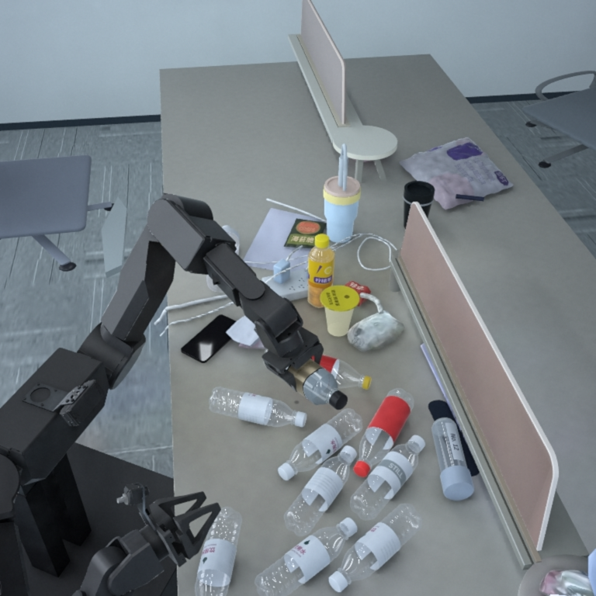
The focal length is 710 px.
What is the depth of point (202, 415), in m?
1.552
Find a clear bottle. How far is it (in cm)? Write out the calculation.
Location: (394, 418)
Edge pixels: (371, 420), (397, 435)
Span in pixels = sqrt((397 - 371)**2 + (435 - 420)**2) = 30 px
True span ~ 6.2 cm
Distance = focal length * true span / span in pixels = 710 * 6.2 / 30 = 146.7 cm
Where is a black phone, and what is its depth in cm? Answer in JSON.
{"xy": [216, 334], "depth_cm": 174.1}
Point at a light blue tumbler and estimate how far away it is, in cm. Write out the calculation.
Location: (345, 189)
Edge pixels: (323, 193), (360, 193)
Span in pixels = 360 - 323 = 37 px
True span ~ 10.2 cm
Distance = focal length * true span / span in pixels = 710 * 10.2 / 37 = 195.7 cm
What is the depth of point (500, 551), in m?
1.308
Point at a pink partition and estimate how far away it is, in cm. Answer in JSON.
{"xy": [331, 74], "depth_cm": 244.1}
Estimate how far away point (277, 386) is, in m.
1.619
